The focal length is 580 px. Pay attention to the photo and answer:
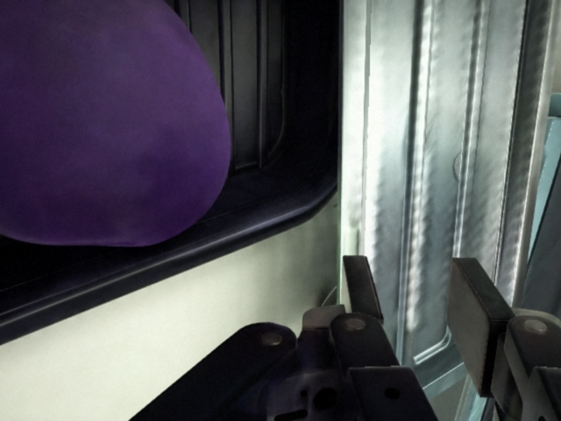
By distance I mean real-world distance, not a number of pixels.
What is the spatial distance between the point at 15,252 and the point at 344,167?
111mm

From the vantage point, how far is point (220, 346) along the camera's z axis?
0.381 ft

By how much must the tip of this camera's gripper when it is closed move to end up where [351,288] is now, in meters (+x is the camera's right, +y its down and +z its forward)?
(-0.019, -0.003, -0.024)

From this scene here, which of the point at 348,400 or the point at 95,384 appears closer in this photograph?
the point at 348,400

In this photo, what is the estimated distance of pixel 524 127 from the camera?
0.277 meters

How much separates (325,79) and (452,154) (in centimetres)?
7.0

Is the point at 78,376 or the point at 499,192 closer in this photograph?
the point at 78,376

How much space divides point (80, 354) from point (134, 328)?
0.89 inches

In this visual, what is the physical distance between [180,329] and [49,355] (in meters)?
0.055

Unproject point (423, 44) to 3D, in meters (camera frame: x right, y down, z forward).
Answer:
(0.055, -0.064, 0.222)

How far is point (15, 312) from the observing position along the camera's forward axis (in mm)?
164

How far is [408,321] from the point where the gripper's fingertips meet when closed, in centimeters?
10.3

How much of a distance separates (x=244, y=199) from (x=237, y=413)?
0.129 metres

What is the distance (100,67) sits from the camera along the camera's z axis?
119mm

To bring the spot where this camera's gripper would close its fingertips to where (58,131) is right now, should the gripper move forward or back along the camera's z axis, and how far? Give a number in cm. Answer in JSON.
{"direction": "back", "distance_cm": 5.3}

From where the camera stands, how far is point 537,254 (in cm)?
37.1

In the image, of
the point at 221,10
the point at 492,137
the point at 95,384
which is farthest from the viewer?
the point at 492,137

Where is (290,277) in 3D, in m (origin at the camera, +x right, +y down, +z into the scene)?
(0.005, 0.033, 0.287)

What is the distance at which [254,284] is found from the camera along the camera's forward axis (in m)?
0.271

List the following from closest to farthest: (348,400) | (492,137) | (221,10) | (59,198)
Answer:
(348,400) → (59,198) → (221,10) → (492,137)

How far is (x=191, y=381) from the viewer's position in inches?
4.15

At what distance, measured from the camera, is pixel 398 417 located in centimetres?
8.9

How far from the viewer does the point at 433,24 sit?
0.739 feet

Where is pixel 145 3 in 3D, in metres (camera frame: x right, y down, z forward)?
(-0.031, -0.047, 0.133)

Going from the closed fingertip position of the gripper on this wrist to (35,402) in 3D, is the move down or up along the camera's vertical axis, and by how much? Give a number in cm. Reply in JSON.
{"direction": "down", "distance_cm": 4.7}

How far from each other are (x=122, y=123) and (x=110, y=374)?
5.61 inches

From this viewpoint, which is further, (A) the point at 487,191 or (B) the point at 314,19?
(A) the point at 487,191
